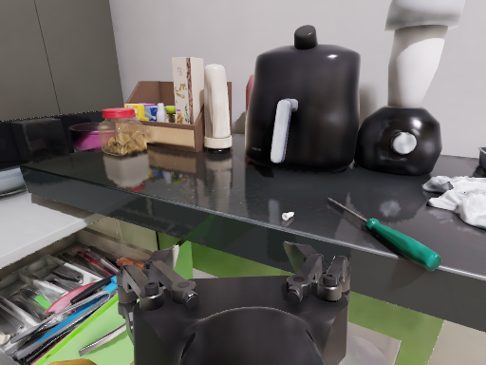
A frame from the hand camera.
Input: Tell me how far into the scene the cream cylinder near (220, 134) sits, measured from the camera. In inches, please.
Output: It's about 28.4 inches away.
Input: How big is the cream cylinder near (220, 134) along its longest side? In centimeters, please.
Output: It's about 22.7 centimeters long.
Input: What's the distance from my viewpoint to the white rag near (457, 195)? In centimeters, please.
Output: About 43.8 centimeters.
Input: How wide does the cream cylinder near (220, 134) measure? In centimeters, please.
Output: roughly 6.8 centimeters
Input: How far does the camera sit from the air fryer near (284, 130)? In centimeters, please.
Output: I'd estimate 52.2 centimeters.
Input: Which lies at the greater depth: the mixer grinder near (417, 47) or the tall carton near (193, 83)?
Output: The tall carton, it's more distant.
